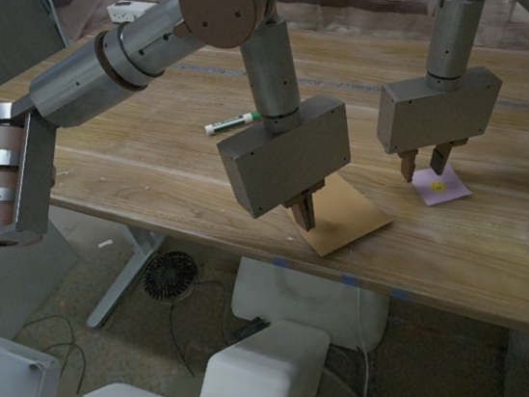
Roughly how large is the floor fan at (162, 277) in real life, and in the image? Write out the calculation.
True size ≈ 21.8 cm
Endpoints: (143, 277), (198, 277)
Size in pixels = 198 - 143 = 55 px
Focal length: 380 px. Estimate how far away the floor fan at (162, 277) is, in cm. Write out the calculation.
Depth = focal length * true size / size in pixels = 380 * 21.8 / 55 = 150.6 cm
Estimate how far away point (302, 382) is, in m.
0.93
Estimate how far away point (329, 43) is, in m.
1.01
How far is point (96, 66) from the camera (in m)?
0.33
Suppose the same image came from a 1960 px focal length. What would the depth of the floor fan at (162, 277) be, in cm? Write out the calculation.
Depth = focal length * true size / size in pixels = 1960 * 21.8 / 55 = 776.9 cm
